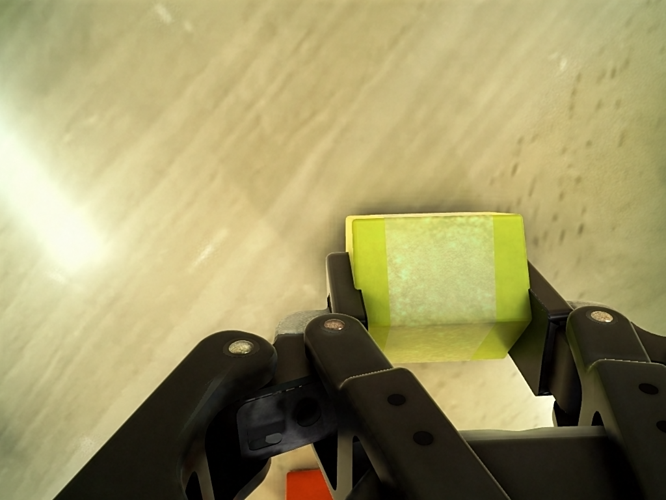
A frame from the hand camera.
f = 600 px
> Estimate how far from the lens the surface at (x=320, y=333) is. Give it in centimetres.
11.4 centimetres
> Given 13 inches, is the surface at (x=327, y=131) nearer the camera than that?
yep
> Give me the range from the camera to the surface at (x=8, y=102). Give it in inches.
6.0 inches
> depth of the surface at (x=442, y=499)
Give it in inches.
2.8 inches
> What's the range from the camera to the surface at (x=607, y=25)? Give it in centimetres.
15.4 centimetres
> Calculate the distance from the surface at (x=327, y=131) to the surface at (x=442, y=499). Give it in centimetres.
11.0 centimetres
